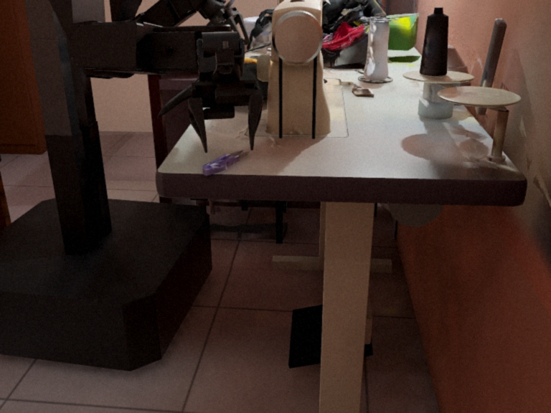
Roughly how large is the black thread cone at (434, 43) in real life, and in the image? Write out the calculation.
Physical span ≈ 11.4 cm
Opposite edges: (433, 75), (437, 7)
Span in pixels = √((437 − 433)² + (75 − 7)²) = 68 px
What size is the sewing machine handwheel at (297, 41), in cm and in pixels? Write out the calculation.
Physical span ≈ 8.1 cm
Opposite edges: (297, 10), (297, 64)
Span in pixels = 64 − 10 = 54 px
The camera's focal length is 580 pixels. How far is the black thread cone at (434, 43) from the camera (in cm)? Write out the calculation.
Depth = focal length × physical span / span in pixels = 580 × 11.4 / 68 = 97.2 cm
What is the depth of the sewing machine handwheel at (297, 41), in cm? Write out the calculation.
Depth = focal length × physical span / span in pixels = 580 × 8.1 / 54 = 87.0 cm
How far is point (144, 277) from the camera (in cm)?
154.6
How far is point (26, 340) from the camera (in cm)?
154.1
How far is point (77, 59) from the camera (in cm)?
108.0
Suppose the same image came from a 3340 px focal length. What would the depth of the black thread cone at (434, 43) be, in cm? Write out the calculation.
Depth = focal length × physical span / span in pixels = 3340 × 11.4 / 68 = 559.9 cm
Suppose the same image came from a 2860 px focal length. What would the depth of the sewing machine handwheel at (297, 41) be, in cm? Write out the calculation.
Depth = focal length × physical span / span in pixels = 2860 × 8.1 / 54 = 429.0 cm
